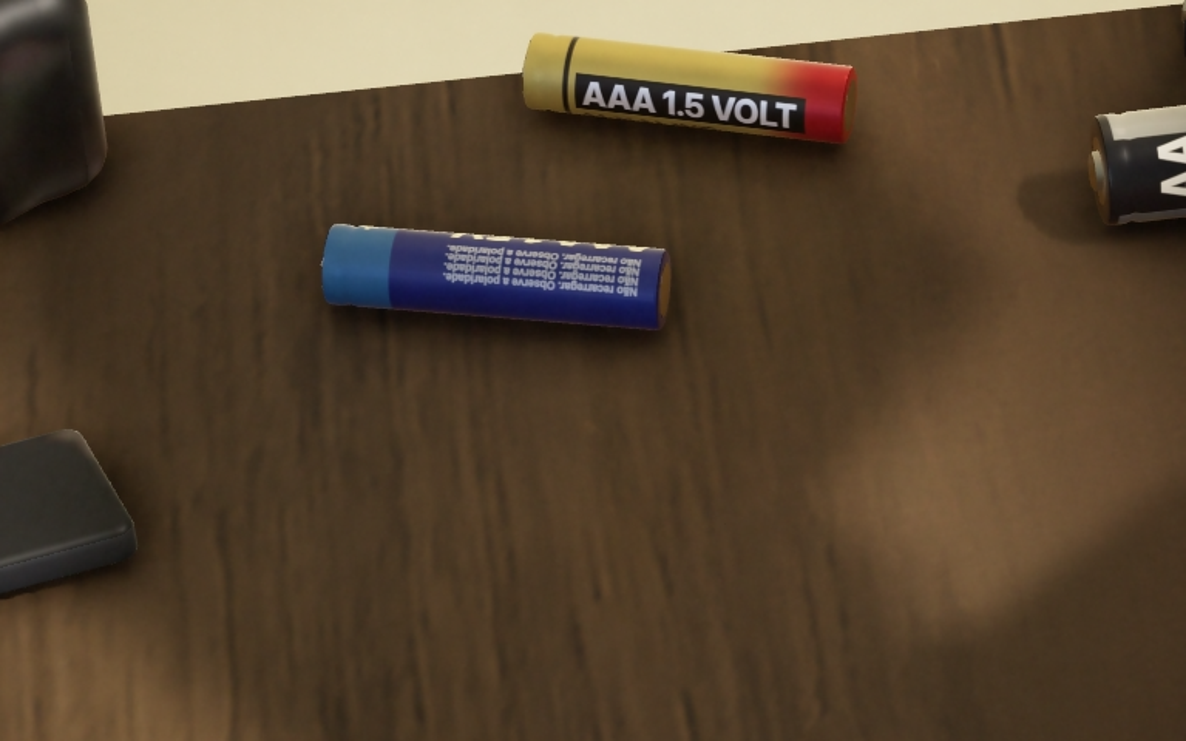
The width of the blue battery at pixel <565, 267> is 0.4 in.
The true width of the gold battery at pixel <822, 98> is 0.4 in.
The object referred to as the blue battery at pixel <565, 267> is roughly 1.8 in long.
